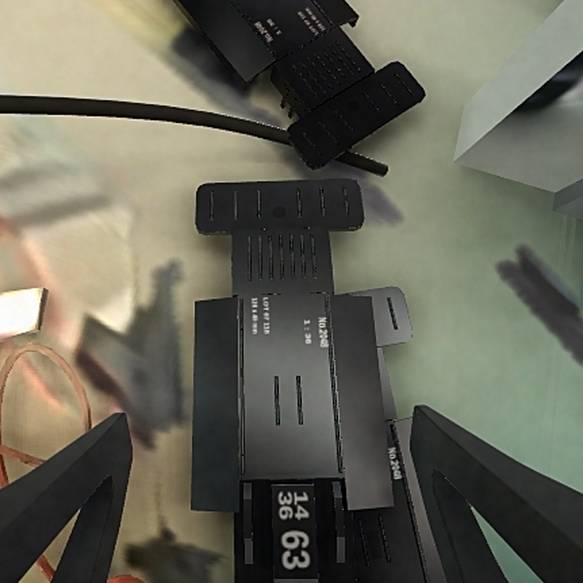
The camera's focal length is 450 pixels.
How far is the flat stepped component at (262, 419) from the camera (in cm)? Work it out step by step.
True size ≈ 4.9 cm
Endpoints: (192, 421), (383, 418)
Size in the image = sqrt((383 - 192)^2 + (421 - 418)^2) = 191 px
Depth = focal length * true size / size in the image = 450 * 4.9 / 191 = 11.5 cm
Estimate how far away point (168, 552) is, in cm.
12.6
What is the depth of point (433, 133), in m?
0.16
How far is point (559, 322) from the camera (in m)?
0.15
